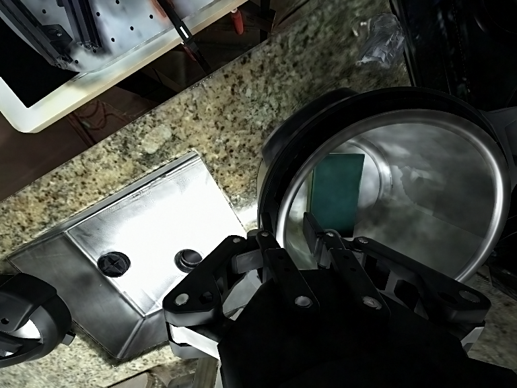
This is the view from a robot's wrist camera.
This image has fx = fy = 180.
Operator: The crumpled wrapper is the target. How far do I shift sideways and vertically to align, in centimetres? Spell it out.
Robot: seventeen centimetres to the right, twenty-two centimetres up
Operator: The spot at pixel column 235, row 154 is the target. How far do I shift sideways and vertically to align, in centimetres? Spell it out.
Robot: six centimetres to the left, four centimetres up
Operator: The spot at pixel column 353, row 142 is the target. How far do I shift sideways and vertically to align, in centimetres? Spell it out.
Robot: twelve centimetres to the right, six centimetres up
Operator: The spot at pixel column 391, row 232 is the target. How far do I shift sideways and vertically to align, in centimetres? Spell it out.
Robot: seventeen centimetres to the right, six centimetres down
Operator: What's the range from the camera to the crumpled wrapper, in centimetres? Spell it out.
Robot: twenty-eight centimetres
Operator: How far is it, along the gripper's heading, from the fingertips to the spot at pixel column 391, row 232, in centimetres? Spell it out.
Robot: seven centimetres
